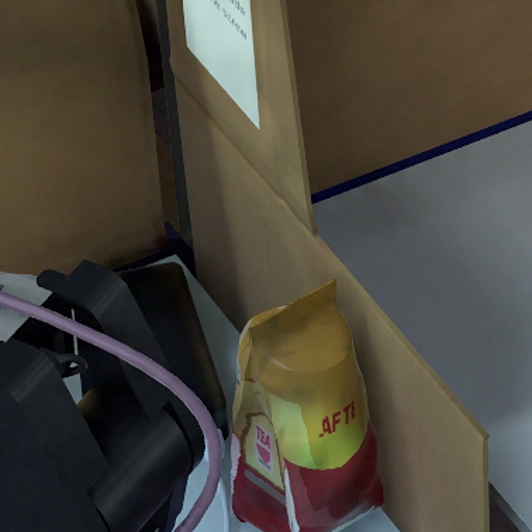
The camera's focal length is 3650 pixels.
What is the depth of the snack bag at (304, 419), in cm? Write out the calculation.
Actual size ≈ 8.6 cm
Edges: (232, 436), (367, 406)
Size in the image = √((367 − 232)² + (436 − 406)²) = 138 px
Distance = focal length × actual size ÷ size in the image = 3650 × 8.6 ÷ 138 = 227.5 cm
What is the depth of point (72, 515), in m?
1.67
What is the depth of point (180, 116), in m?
2.36
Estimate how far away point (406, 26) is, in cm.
247.8
